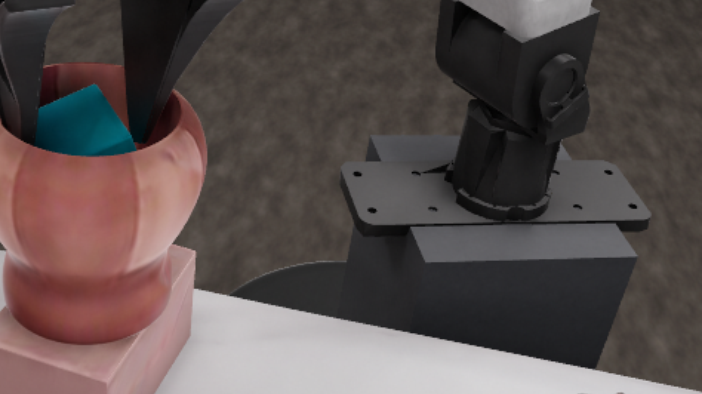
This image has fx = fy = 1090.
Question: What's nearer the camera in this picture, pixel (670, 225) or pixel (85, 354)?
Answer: pixel (85, 354)

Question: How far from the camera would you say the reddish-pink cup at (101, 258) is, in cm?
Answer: 43.2 cm

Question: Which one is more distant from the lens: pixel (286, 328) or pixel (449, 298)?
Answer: pixel (449, 298)

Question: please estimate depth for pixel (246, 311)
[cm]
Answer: 59.1 cm

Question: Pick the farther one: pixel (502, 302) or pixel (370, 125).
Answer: pixel (370, 125)

